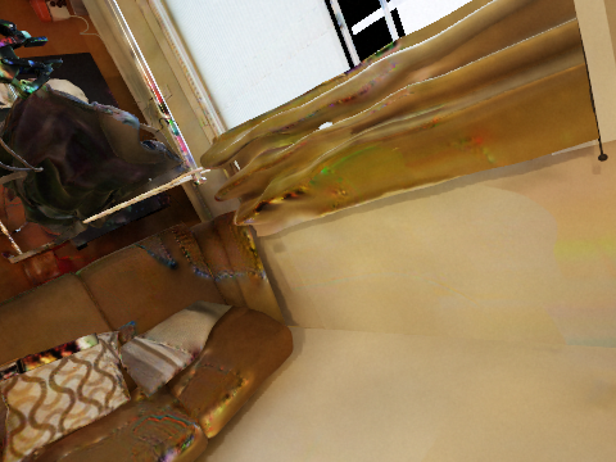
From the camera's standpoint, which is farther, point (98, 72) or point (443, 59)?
point (98, 72)

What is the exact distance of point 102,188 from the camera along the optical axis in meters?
1.02

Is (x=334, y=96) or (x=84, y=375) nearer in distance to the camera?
(x=334, y=96)

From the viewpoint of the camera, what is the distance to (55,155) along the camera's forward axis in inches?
35.00

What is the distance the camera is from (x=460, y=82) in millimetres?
1049

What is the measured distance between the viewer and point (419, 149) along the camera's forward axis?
1.27m

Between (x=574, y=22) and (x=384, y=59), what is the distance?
1.584ft

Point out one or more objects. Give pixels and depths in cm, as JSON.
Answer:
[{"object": "metal clothes rack", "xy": [127, 35], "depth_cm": 71.1}, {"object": "striped pillow", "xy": [139, 358], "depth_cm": 159.2}, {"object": "curtain", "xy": [503, 104], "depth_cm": 102.9}]

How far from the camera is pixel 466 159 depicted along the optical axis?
120.7 cm

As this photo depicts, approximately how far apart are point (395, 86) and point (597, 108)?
2.017 feet

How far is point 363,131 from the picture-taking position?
1.37 metres

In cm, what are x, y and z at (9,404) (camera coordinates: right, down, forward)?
(-112.7, 65.5, 123.9)

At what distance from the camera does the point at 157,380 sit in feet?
4.97

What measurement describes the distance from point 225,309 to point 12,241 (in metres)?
1.14

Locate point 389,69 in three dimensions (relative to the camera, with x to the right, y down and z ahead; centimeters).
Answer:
(26.9, -53.6, 113.8)

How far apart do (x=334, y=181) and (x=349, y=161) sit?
0.462 feet

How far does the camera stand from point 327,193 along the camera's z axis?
1.56 meters

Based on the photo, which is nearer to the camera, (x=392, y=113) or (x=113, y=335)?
(x=392, y=113)
